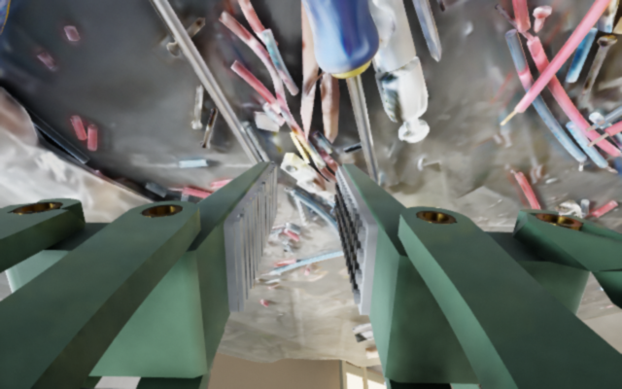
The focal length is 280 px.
remaining stroke from fingertips to the surface at <121, 143>: 3 cm.
TCP to the surface at <199, 184> along tool axis: 4 cm.
gripper-frame offset to the surface at <170, 104>: Left by 6 cm, then up by 4 cm, then forward by 2 cm.
lateral correction for the surface at <121, 143>: Left.
Image up/down needed from the gripper axis for the surface at <121, 143>: Up.
